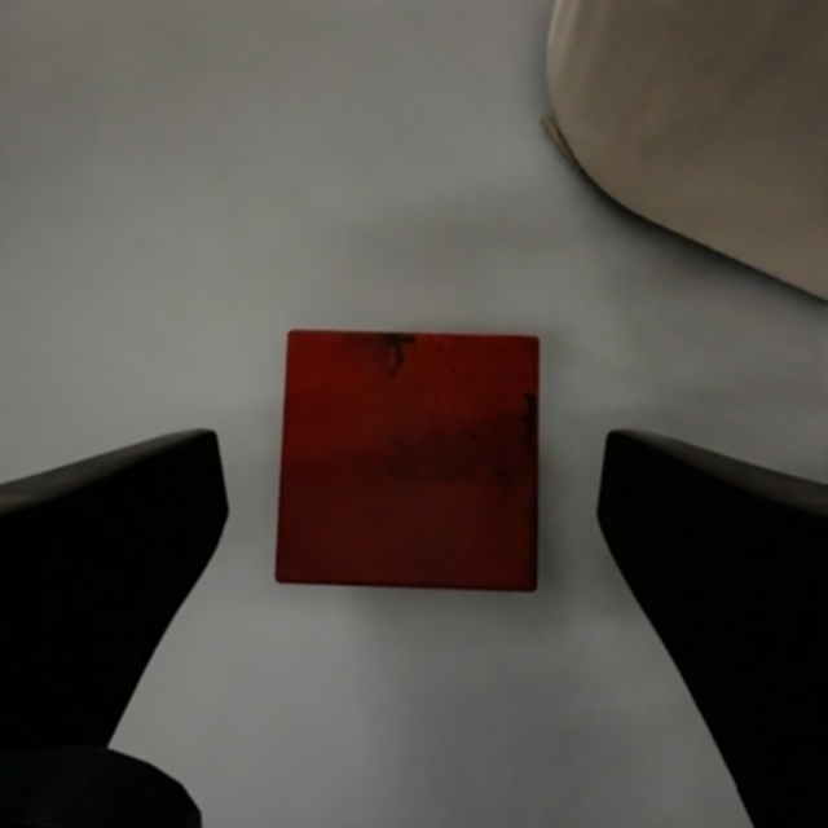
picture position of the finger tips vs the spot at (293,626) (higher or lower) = higher
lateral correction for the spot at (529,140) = right
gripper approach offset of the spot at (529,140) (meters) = 0.077
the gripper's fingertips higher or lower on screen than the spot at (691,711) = higher
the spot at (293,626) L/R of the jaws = left
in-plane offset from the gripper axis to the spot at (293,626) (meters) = 0.034 left / 0.058 down
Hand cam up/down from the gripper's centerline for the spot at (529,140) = up
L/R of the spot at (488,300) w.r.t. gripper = right
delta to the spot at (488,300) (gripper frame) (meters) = 0.022 right / 0.028 up / 0.056 forward
